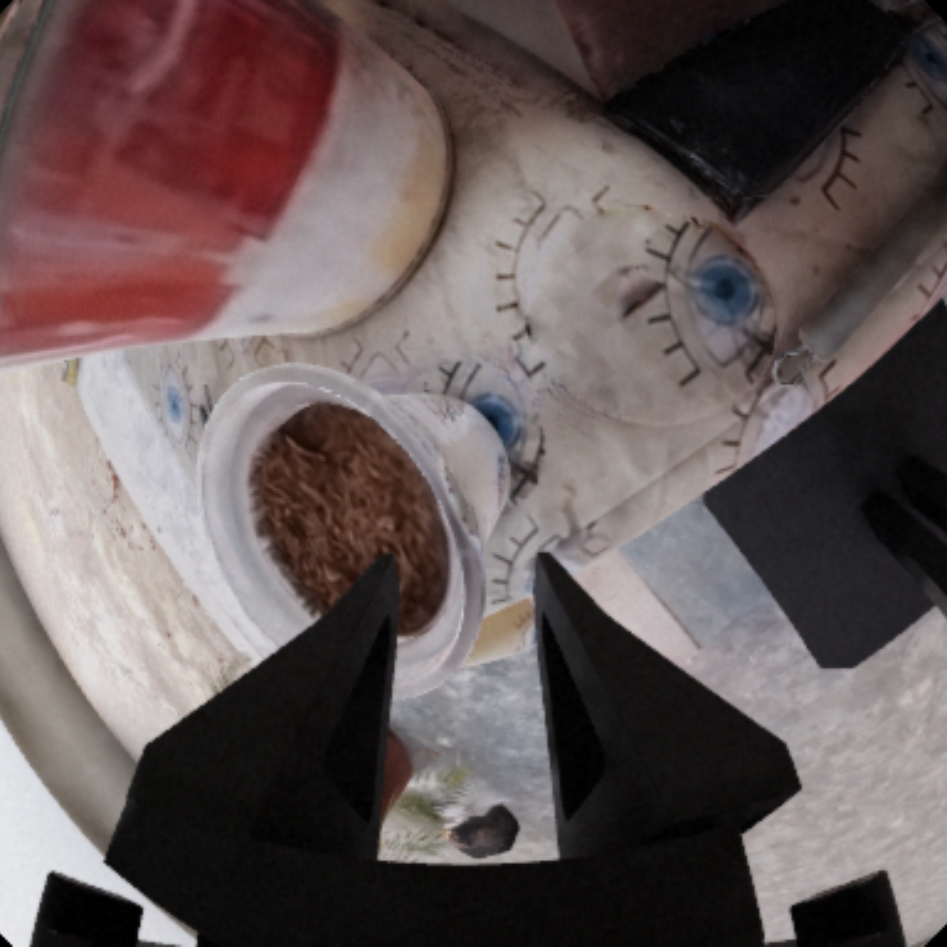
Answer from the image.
(1) Which way should the end effector shift to line up with the black tray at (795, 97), left or right?
A) right
B) left
Solution: A
(2) Forward gap along the tool axis between gripper tips and the black tray?
A) 164 millimeters
B) 97 millimeters
Solution: B
(3) How big is the sideways gap from the hand to the hand trowel, and which way?
A) right 147 millimeters
B) left 147 millimeters
Solution: A
(4) How much approach distance remains between the fingertips and the hand trowel?
A) 24 millimeters
B) 49 millimeters
Solution: B
